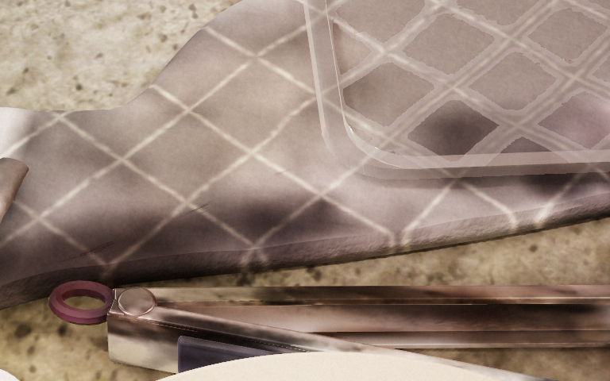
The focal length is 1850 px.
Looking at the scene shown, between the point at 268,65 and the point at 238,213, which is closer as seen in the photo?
the point at 238,213

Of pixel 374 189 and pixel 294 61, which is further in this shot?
pixel 294 61

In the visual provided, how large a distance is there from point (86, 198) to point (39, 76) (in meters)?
0.08

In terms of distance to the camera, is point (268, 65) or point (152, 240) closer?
point (152, 240)

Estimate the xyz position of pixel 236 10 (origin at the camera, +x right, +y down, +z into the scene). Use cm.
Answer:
(-2.6, -6.8, 69.8)

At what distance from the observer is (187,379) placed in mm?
553

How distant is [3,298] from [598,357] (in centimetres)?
19.4

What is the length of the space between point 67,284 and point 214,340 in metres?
0.05

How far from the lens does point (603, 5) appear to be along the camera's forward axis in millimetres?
711

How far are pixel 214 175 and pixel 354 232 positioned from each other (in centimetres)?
5.4

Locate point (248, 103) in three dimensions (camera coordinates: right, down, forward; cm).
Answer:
(-2.0, -3.1, 66.2)

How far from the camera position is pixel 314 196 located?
2.074ft

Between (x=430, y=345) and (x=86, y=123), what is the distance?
14.9 centimetres

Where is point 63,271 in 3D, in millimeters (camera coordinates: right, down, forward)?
(-79, 27, 602)

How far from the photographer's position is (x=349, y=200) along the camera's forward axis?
631 millimetres

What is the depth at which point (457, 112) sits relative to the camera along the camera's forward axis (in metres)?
0.66

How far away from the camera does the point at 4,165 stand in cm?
62.9

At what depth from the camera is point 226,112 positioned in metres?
0.66

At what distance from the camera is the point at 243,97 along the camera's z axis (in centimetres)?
66.4

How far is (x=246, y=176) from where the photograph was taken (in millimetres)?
636

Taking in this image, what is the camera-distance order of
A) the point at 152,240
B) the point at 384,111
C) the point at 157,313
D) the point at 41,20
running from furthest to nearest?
the point at 41,20 > the point at 384,111 > the point at 152,240 > the point at 157,313

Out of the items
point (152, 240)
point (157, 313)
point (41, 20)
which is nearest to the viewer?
point (157, 313)
